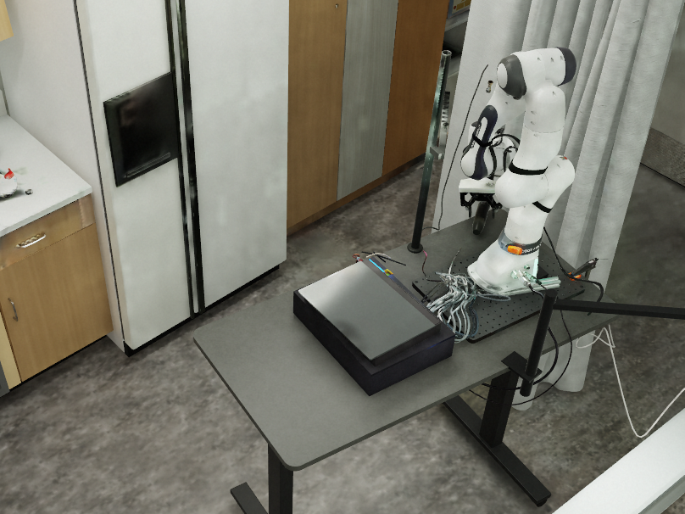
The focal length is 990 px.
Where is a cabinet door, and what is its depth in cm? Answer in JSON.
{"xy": [359, 121], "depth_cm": 455.0}
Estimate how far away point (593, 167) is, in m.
3.220
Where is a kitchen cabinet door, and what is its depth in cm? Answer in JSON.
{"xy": [58, 282], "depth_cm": 387.0}
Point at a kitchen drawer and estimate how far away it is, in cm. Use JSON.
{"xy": [16, 249], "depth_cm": 363.1}
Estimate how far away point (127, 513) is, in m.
3.728
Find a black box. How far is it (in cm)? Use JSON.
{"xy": [430, 356], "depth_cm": 286.9}
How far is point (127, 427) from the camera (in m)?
4.010
